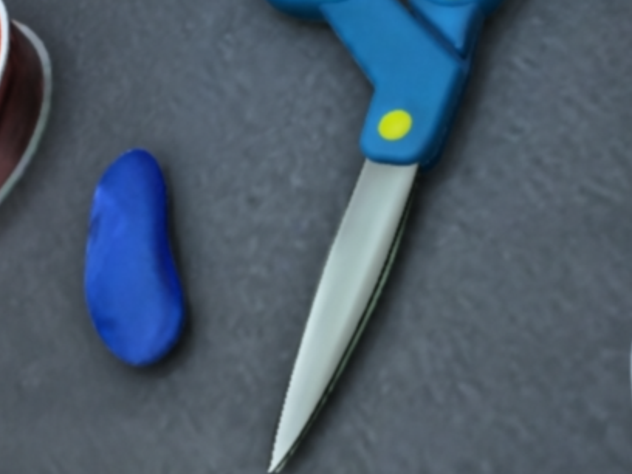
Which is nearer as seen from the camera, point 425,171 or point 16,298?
point 425,171

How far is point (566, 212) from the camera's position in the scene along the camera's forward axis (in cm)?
25.6

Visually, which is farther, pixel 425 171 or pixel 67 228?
pixel 67 228

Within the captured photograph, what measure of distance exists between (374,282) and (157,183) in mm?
76

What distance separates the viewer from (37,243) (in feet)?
1.040

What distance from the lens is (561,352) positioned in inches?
9.45

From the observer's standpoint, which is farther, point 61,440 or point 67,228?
point 67,228

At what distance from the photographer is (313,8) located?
30.5cm

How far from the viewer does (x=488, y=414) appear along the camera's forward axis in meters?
0.239

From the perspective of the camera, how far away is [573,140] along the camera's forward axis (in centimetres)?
26.3

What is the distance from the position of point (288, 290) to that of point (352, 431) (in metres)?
0.042

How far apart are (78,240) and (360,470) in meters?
0.115

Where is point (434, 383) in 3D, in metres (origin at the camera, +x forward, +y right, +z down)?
(0.247, 0.027, 0.033)

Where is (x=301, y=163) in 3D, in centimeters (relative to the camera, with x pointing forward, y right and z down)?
(29.2, -0.4, -2.0)

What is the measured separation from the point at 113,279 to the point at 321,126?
0.227 feet

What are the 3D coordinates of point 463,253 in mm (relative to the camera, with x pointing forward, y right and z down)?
(258, 35, 4)

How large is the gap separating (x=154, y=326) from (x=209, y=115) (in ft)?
0.230

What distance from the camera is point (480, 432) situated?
0.238 metres

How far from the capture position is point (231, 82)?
1.038ft

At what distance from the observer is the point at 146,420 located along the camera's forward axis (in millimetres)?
271

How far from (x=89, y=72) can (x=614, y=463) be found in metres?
0.204
